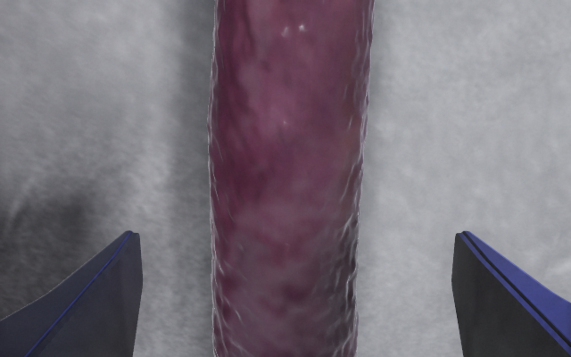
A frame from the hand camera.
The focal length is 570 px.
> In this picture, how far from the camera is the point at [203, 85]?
137 mm.
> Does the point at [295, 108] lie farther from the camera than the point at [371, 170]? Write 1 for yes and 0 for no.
0
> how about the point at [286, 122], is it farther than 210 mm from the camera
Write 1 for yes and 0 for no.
0
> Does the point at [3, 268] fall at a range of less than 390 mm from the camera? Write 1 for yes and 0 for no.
1
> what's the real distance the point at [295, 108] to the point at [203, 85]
42 mm.
